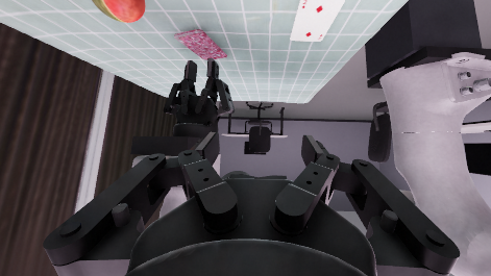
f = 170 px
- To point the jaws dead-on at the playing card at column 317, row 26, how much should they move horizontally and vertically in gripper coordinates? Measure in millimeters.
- right by 85 millimeters / up by 128 millimeters
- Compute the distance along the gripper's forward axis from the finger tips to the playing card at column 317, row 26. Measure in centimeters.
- 14.5 centimeters
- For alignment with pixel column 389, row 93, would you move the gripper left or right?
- right
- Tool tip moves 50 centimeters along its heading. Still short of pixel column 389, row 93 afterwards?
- no
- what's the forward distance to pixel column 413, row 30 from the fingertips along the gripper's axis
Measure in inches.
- 8.8 inches
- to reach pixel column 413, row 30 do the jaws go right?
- yes
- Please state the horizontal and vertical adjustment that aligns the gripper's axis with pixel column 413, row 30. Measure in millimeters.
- right by 297 millimeters / up by 137 millimeters
